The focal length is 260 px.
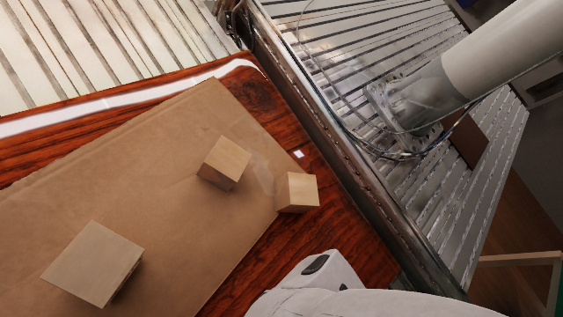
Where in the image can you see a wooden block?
(100, 260)

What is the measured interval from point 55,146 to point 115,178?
0.09 m

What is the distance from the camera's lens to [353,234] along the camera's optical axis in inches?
22.17

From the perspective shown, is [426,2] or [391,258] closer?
[391,258]

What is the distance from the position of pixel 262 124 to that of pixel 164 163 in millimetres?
217

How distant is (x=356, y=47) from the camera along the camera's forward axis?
0.73m

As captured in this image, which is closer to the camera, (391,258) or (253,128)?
(253,128)

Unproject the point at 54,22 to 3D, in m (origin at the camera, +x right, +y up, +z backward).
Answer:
(-0.382, 0.228, -0.440)

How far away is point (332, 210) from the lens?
1.844 feet

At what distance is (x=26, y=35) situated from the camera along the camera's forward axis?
0.42 m

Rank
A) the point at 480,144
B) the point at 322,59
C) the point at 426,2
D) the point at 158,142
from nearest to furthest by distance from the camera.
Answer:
the point at 158,142 → the point at 322,59 → the point at 480,144 → the point at 426,2

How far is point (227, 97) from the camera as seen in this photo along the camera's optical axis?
0.54 metres

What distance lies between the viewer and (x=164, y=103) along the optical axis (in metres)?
0.47

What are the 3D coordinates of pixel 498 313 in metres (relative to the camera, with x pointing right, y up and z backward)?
(0.083, -0.059, -0.101)

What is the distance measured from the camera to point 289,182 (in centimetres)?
45.9

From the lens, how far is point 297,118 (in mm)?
637

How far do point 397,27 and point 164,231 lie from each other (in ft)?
3.22

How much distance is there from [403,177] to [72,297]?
62.1 centimetres
